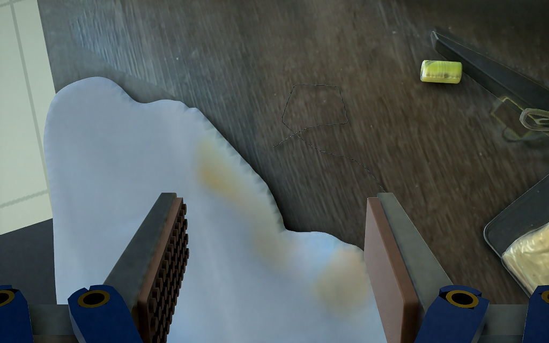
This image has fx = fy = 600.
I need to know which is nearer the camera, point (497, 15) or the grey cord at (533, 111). grey cord at (533, 111)
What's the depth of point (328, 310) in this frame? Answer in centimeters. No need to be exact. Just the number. 33
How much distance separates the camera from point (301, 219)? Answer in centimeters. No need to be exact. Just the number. 35
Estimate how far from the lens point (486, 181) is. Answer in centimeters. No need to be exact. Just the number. 35
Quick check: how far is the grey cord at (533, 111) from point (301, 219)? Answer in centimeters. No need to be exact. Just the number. 14
